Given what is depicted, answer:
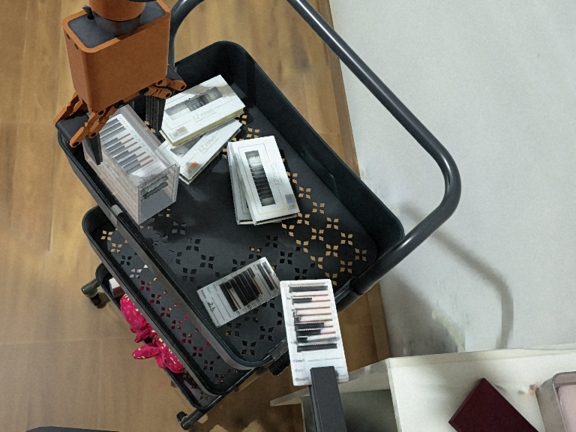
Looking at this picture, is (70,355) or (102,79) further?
(70,355)

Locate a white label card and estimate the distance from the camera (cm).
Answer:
(237,298), 67.7 cm

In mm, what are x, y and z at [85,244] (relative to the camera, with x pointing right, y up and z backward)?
(-485, -69, -1329)

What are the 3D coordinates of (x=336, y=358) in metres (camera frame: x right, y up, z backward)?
(0.044, -0.129, -0.504)

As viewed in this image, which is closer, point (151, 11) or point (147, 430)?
point (151, 11)

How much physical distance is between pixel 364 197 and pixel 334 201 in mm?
58

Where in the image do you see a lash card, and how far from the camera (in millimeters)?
[324,334], 512 millimeters

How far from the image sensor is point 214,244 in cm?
70.1

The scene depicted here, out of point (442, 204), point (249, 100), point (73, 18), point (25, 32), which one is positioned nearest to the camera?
point (73, 18)

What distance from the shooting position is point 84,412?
1180mm

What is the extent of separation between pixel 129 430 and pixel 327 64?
1.183 m

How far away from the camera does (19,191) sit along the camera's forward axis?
4.414 feet

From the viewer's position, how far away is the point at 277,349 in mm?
594

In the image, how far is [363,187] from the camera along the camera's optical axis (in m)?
0.712

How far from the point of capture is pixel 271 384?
4.254ft

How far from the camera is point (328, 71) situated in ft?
5.695

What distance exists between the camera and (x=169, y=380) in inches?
49.08

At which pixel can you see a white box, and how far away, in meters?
(238, 196), 0.722 meters

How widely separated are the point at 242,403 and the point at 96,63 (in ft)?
3.230

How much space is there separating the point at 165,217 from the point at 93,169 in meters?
0.110
